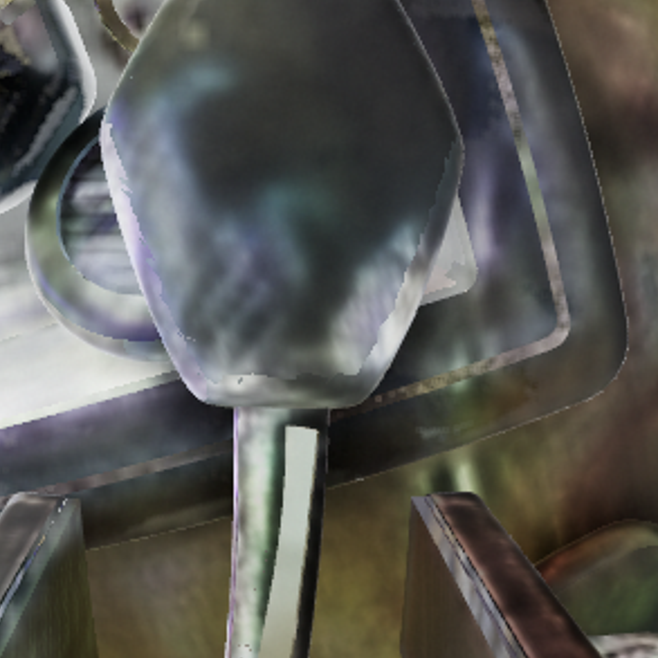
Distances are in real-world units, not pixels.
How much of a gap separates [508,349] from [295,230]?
0.03 meters

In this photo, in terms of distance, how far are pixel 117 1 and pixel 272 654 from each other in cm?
8.5

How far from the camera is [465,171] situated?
0.248 ft

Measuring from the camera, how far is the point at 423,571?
67mm

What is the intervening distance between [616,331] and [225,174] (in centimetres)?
5.1

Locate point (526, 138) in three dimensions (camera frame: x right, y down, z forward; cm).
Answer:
(2.3, -2.1, 7.5)

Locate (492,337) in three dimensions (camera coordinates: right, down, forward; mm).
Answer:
(19, 1, 79)

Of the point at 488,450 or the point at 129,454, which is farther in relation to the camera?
the point at 488,450

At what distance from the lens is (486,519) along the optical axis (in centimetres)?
6.6

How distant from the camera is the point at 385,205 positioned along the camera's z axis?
0.06m

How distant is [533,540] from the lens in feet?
0.37

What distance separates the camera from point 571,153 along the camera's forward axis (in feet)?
0.25

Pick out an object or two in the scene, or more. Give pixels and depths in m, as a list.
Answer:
- dark grey car key (317, 187): 0.061 m

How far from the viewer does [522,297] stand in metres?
0.08

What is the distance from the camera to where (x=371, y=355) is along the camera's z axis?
0.06 meters

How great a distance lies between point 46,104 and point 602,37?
8.5 cm

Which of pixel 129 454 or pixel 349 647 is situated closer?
pixel 129 454
